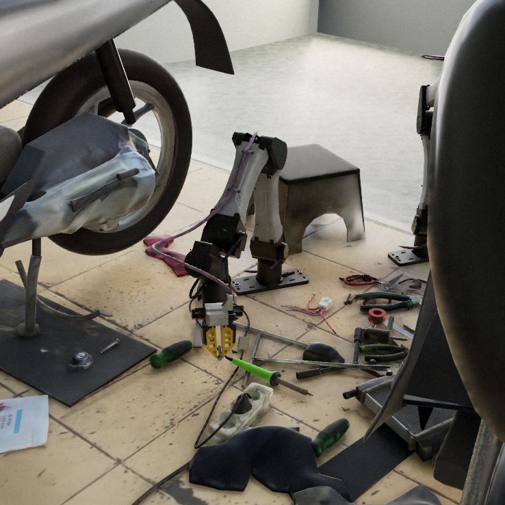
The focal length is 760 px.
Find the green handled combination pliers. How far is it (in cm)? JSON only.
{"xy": [404, 299], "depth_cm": 188.5}
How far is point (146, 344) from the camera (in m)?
1.681
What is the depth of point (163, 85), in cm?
187.1
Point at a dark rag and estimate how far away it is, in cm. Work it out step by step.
Position in the image: (280, 447)
Edges: (269, 489), (275, 425)
Span in pixels = √((275 - 269)² + (489 - 425)²) = 64 px
Physical span ≈ 12.0 cm
Distance = focal length × physical span / span in pixels = 760 × 12.0 / 64 = 142.5 cm
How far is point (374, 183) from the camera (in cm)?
282.0
